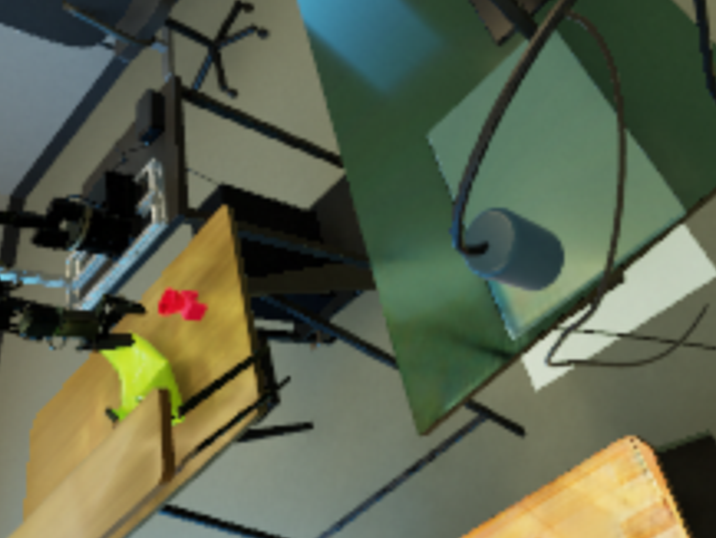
[request] what is distance of pixel (193, 272) to the camera
(in inches)
[reply] Approx. 43.9in
[request] How far into the scene is pixel (107, 526), counting from the camera? (in inches)
[reply] Approx. 31.5in
[request] which one is more distant pixel (288, 262) or pixel (242, 404)
[reply] Pixel (288, 262)
[request] Give me the direct distance from pixel (199, 354) to pixel (348, 295). (in inches)
[reply] Approx. 27.9in
[request] Farther one, pixel (239, 212) or pixel (199, 354)?
[reply] Pixel (239, 212)
